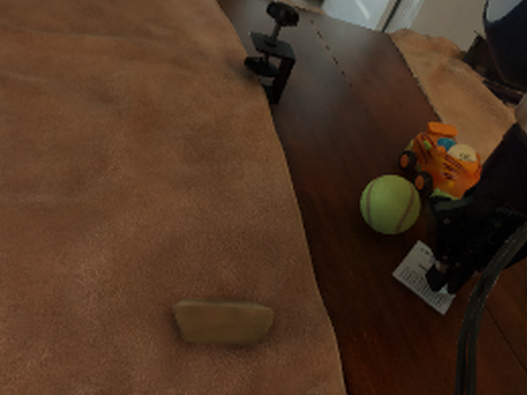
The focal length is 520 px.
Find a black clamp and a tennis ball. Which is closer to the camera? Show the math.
Black clamp: pixel (269, 49), depth ≈ 64.1 cm
Tennis ball: pixel (391, 212), depth ≈ 52.8 cm
Depths: 52.8 < 64.1
Closer: tennis ball
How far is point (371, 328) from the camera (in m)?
0.456
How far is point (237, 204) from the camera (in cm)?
49.9
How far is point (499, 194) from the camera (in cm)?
41.7
